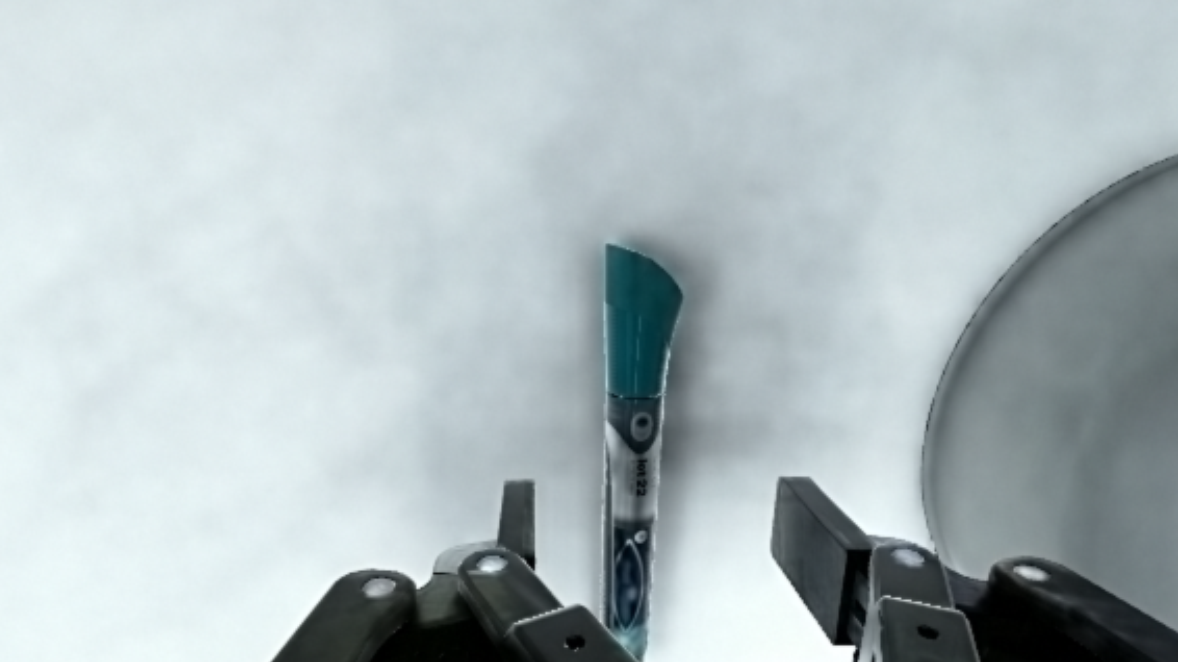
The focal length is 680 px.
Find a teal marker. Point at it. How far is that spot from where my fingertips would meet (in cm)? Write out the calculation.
Where the fingertips would meet: at (652, 505), depth ≈ 17.0 cm
Teal marker: at (633, 567), depth ≈ 20.3 cm
Forward = object depth − fingertip depth = 20.3 − 17.0 = 3.3 cm
Right of the fingertips ≈ -0.1 cm
Down from the fingertips ≈ 2.3 cm
Straight-line distance = √(forward² + right² + down²) = √(3.3² + (-0.1)² + 2.3²) = 4.0 cm
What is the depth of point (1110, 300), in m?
0.169
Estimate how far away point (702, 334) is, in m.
0.199
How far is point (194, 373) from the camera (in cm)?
19.6
